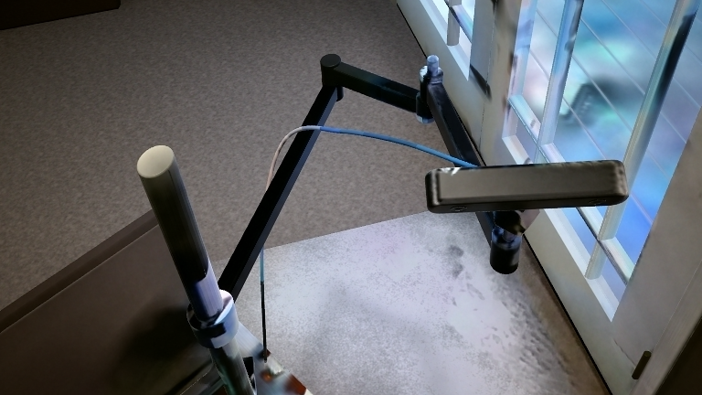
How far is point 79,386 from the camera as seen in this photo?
81.6 centimetres

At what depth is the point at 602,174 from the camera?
60.2cm

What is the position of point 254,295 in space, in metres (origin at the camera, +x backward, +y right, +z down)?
(-1.947, -0.268, 0.273)

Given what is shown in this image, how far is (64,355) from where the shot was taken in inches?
33.23

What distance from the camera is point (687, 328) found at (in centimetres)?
127.9

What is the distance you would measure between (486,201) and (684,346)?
91.0 centimetres

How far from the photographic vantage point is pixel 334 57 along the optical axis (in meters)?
0.97

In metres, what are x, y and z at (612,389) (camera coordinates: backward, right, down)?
(-1.674, 0.626, 0.460)

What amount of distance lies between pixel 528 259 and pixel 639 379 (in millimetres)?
526

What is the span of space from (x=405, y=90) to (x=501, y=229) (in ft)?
0.95

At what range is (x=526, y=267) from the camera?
1.96m

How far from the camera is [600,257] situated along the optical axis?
161.6 cm

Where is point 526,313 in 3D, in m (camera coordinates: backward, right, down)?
(-1.865, 0.469, 0.308)

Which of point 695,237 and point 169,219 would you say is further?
point 695,237

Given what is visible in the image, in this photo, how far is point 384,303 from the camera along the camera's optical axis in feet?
6.26

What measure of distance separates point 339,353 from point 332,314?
0.12m

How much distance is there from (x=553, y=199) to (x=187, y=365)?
0.47 metres

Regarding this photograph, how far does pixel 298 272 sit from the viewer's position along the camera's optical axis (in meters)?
1.99

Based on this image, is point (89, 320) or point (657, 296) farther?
point (657, 296)

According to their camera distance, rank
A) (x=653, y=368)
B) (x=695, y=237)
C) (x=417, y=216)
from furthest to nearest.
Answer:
1. (x=417, y=216)
2. (x=653, y=368)
3. (x=695, y=237)

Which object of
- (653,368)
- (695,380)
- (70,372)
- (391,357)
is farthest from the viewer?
(391,357)

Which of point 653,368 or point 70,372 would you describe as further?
point 653,368

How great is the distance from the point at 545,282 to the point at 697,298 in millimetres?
704
